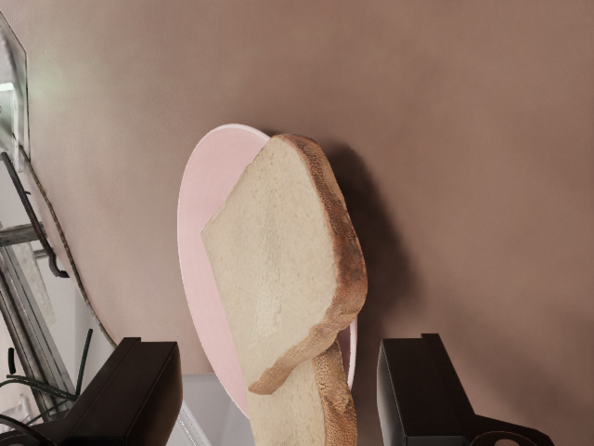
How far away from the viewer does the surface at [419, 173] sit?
About 28.9 centimetres
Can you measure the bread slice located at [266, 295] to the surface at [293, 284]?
About 3.1 centimetres
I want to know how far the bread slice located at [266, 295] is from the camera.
About 33.2 centimetres
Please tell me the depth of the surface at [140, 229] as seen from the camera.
About 60.7 centimetres
